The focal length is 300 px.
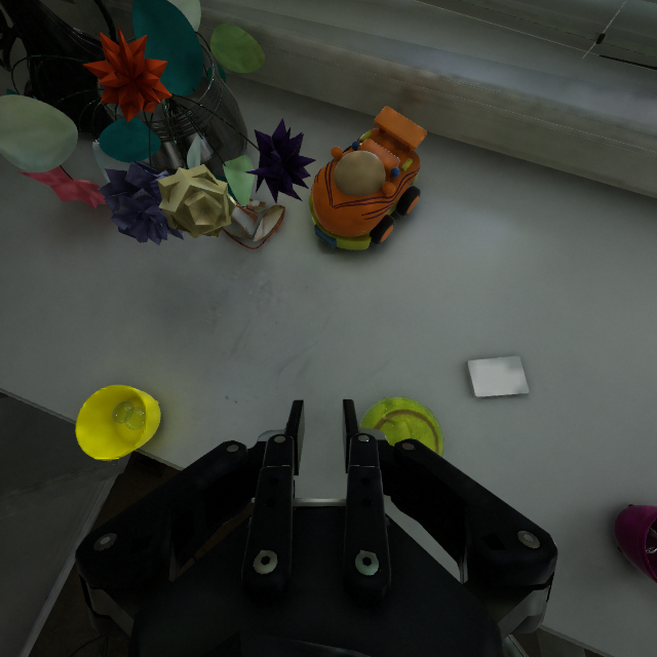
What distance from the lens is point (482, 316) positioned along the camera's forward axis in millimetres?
289

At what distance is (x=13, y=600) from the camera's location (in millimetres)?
987

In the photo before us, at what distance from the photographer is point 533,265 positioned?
0.984 feet

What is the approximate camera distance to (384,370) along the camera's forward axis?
0.279 metres

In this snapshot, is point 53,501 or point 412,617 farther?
point 53,501

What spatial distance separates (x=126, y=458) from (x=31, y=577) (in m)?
0.441

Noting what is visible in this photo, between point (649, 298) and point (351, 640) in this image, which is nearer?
point (351, 640)

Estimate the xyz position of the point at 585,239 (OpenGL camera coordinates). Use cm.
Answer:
(26.4, 9.1, -30.5)

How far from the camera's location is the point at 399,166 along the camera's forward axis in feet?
0.881

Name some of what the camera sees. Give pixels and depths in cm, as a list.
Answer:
- colourful flower decoration [187,106]: 32.6 cm
- white rectangular tile [497,375]: 27.1 cm
- pink cup [635,527]: 22.3 cm
- orange toy [370,196]: 25.7 cm
- yellow cup [102,436]: 25.4 cm

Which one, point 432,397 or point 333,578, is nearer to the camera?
point 333,578

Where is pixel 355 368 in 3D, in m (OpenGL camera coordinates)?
(0.026, -0.037, -0.280)

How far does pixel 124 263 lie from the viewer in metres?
0.307

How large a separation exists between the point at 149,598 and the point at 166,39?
281 mm

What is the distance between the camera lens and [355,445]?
0.410 feet

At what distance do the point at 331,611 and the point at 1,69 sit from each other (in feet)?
2.079

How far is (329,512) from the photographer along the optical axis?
96 millimetres

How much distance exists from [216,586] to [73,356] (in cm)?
30.5
